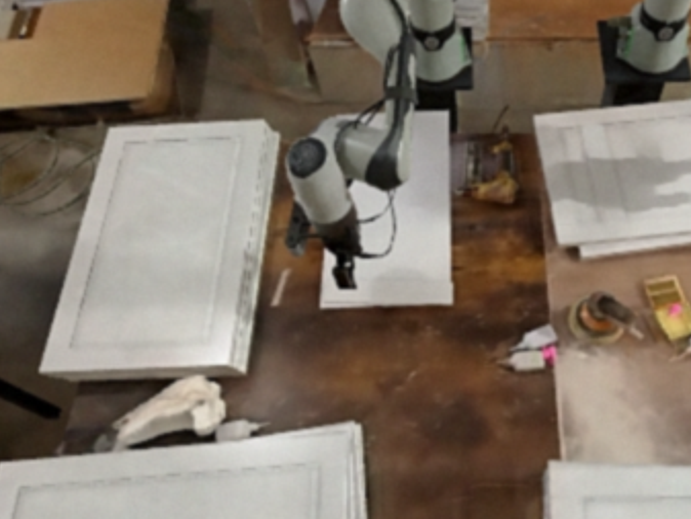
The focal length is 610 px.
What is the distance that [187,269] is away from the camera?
1433 millimetres

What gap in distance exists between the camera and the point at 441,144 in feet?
5.125

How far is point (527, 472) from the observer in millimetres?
1105

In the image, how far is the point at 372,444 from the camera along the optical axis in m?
1.205

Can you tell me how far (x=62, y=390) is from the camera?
242.4 cm

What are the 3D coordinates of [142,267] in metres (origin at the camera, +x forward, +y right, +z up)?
(1.460, -0.434, -0.025)

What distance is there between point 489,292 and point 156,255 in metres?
0.744

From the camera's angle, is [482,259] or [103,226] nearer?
[482,259]

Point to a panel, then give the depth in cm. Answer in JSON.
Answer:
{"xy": [165, 290], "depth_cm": 141.5}

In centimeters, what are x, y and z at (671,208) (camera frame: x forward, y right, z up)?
(131.7, 74.9, 12.4)

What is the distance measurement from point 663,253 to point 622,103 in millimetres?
597

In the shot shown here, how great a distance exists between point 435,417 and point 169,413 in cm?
51.1

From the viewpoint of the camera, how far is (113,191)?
62.82 inches

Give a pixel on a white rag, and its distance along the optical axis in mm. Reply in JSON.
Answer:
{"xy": [177, 407], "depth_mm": 1215}

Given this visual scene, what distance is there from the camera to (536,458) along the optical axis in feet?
3.661

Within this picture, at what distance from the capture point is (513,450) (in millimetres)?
1134

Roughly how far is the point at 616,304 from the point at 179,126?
114.4cm

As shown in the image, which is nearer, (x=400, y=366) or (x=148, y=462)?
(x=148, y=462)

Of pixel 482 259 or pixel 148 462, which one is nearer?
pixel 148 462
